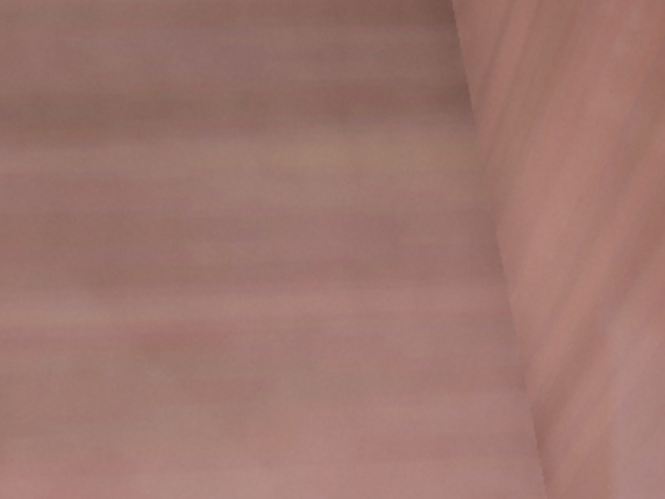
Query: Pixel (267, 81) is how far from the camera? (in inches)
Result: 13 inches
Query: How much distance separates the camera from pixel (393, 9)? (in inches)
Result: 14 inches
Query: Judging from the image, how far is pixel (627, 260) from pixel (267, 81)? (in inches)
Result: 5 inches
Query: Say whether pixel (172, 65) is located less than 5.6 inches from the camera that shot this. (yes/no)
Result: no
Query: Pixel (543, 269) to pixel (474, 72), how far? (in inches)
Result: 3 inches
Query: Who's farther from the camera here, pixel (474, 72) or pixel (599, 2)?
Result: pixel (474, 72)
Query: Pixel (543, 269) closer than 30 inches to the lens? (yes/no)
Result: yes
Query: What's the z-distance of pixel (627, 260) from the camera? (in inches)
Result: 9 inches
